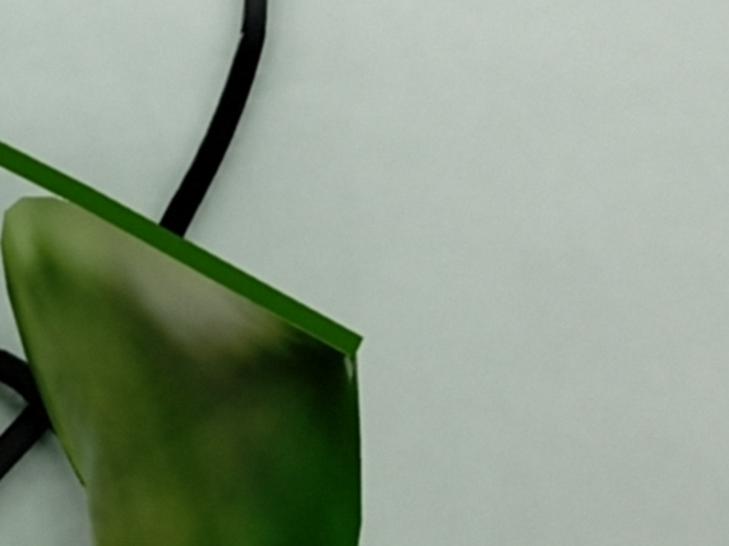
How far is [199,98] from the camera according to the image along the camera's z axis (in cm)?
31.7

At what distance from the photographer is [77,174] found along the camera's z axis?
30.7 centimetres

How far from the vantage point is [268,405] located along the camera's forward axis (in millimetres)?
158

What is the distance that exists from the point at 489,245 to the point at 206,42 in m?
0.062

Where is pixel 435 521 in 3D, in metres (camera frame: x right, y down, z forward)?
(0.010, 0.035, 0.275)

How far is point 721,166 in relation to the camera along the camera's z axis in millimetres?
311

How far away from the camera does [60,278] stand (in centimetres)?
17.9

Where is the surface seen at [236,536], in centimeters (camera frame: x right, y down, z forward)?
(-1.1, 2.2, 16.2)

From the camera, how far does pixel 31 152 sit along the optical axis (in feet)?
1.016

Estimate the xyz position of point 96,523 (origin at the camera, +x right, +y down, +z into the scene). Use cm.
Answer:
(-2.7, 2.5, 19.2)

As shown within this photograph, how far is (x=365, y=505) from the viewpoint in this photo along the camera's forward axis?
0.276m

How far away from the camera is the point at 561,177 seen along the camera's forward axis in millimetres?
309

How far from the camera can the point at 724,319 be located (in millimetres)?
294
